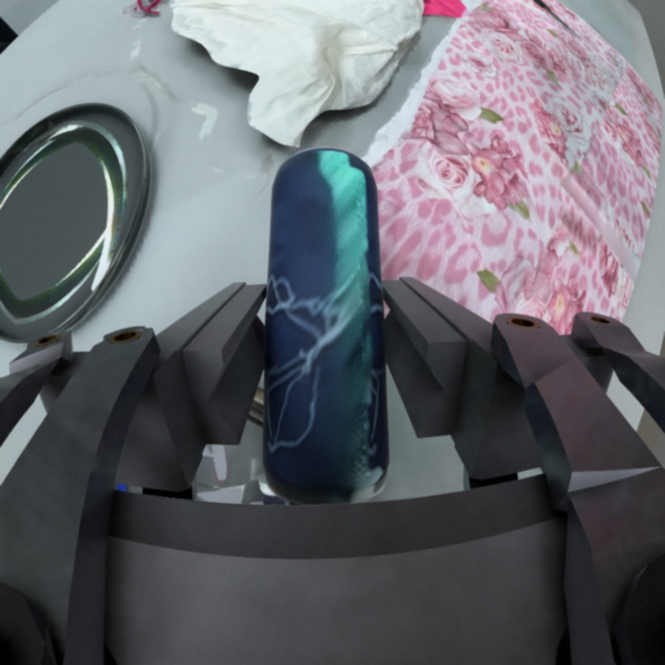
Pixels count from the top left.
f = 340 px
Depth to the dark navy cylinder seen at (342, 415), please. It's about 8.4 cm away.
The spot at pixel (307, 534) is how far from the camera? 2.1 cm.
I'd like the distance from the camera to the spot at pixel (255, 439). It's about 18.3 cm away.
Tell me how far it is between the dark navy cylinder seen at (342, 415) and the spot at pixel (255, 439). I'd say 11.7 cm.
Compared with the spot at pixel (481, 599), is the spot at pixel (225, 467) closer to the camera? No.
